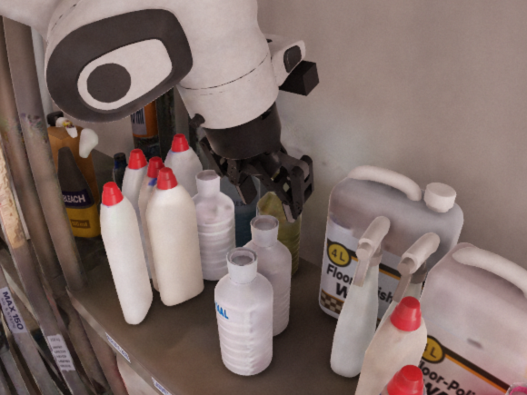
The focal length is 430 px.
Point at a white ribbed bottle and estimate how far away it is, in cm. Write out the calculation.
Location: (248, 357)
Endpoints: (218, 323), (272, 323)
Apparent size = 272 - 218 = 54 px
True size ~ 8.1 cm
Distance = focal length * true size / apparent size = 430 * 8.1 / 54 = 64.5 cm
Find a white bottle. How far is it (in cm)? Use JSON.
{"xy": [127, 263], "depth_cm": 66.2}
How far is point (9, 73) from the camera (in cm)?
55.3
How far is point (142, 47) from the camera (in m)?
0.25
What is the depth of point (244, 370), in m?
0.66
